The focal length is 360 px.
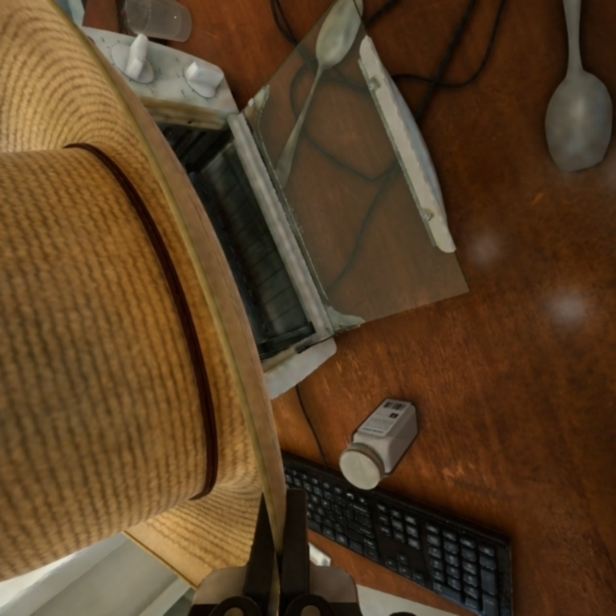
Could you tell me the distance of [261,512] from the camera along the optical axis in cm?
11.0

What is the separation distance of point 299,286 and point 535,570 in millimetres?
395

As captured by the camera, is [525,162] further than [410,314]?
No

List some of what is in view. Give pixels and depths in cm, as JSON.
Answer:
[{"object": "silver spoon", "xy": [583, 138], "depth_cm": 25.5}, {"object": "glass jar", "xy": [383, 430], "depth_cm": 36.6}]

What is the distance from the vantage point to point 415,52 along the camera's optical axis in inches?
12.48

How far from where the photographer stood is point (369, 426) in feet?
1.236

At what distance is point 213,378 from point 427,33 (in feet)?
1.114

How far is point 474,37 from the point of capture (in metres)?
0.289

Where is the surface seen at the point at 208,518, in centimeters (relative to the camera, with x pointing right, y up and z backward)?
(-6.6, -14.0, -24.0)

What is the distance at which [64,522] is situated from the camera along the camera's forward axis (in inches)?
4.65

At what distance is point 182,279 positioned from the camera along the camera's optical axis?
0.474 ft

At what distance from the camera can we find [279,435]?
0.579m

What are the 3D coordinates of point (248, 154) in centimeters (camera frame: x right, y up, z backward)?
(-6.8, 17.6, -41.2)

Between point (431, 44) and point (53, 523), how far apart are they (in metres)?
0.399

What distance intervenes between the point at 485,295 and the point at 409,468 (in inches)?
9.35

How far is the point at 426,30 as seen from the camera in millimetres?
308

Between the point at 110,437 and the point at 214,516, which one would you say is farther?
the point at 214,516

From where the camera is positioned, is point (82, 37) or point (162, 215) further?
point (162, 215)
